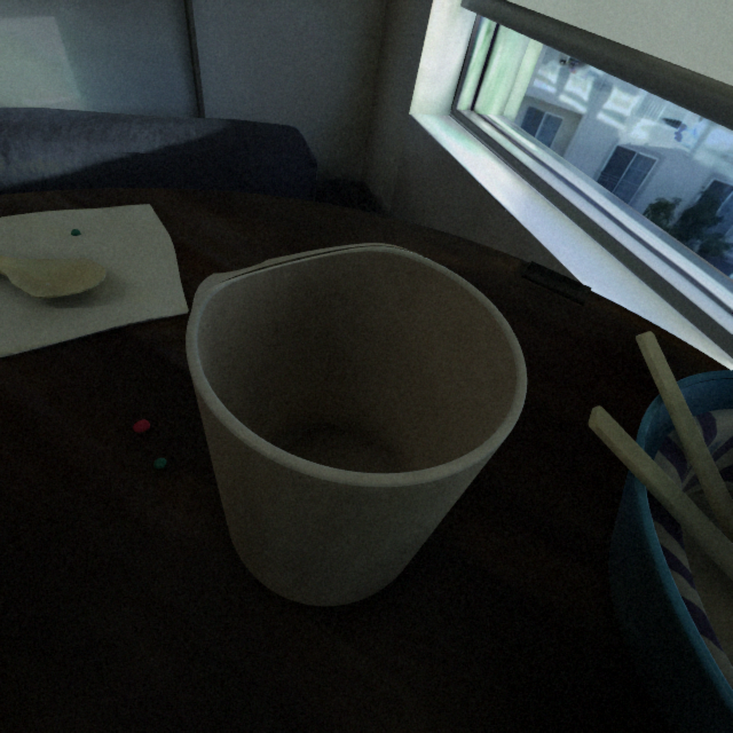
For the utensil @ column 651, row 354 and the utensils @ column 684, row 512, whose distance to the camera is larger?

Looks like the utensil.

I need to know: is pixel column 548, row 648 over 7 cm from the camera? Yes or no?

Yes

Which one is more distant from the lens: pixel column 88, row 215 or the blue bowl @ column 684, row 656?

Pixel column 88, row 215 is farther.

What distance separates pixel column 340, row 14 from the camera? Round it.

Close to 127 cm.

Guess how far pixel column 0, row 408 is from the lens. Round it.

Close to 18 cm.

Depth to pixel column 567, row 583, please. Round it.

About 17 cm from the camera.

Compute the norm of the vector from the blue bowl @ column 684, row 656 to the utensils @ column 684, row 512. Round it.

It's about 4 cm.

